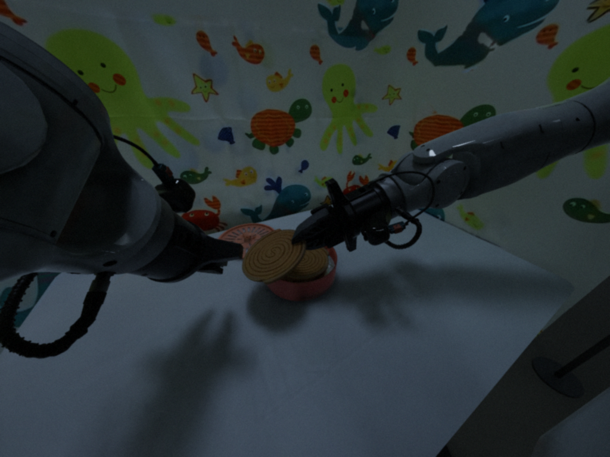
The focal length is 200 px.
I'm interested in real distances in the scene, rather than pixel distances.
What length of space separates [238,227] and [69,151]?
1.677 feet

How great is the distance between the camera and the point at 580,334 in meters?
1.083

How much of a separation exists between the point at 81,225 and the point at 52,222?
5.8 centimetres

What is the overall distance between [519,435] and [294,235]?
120.3 cm

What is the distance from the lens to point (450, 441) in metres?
0.741

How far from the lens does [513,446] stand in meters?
0.730

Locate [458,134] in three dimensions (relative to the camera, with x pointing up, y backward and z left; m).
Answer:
(0.144, -0.307, -0.235)

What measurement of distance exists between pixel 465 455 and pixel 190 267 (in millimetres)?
1144

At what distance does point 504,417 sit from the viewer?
797 mm

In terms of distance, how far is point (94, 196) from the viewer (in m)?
0.147

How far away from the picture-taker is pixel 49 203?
90 millimetres

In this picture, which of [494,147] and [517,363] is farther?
[517,363]

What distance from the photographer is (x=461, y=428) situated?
77.0 cm

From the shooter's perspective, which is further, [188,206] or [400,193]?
[400,193]

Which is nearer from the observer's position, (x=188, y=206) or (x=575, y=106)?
(x=188, y=206)

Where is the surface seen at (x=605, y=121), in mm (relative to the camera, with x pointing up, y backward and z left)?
(141, -262, -393)

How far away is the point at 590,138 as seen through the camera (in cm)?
27.4
